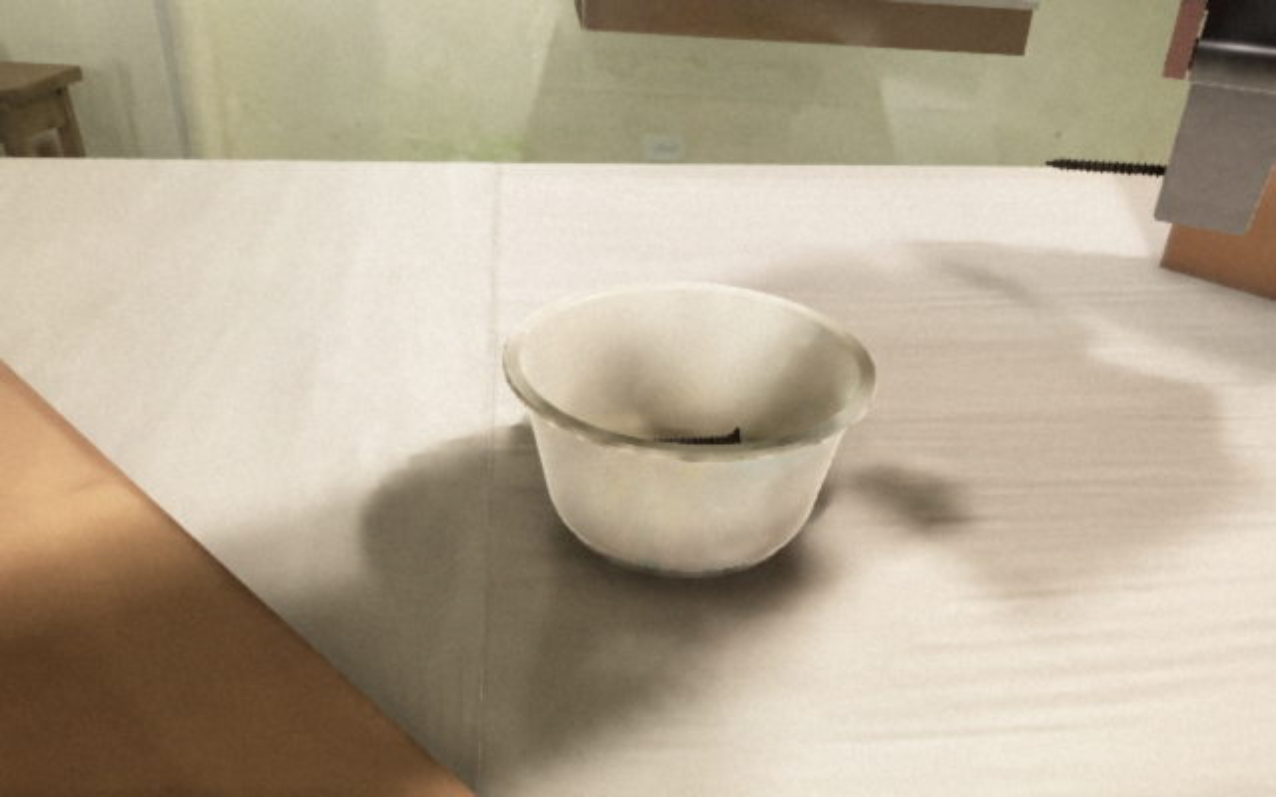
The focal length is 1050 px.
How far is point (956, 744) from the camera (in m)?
0.211
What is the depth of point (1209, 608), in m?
0.251
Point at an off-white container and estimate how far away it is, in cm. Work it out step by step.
Location: (623, 483)
Edge pixels: (534, 429), (847, 429)
Size in pixels = 847 − 534 = 313 px
Actual size ≈ 7.1 cm
Distance = focal length × actual size ÷ size in pixels = 1050 × 7.1 ÷ 313 = 23.8 cm
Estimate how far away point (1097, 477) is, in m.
0.300
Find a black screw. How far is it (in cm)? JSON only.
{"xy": [1133, 170], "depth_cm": 26.0}
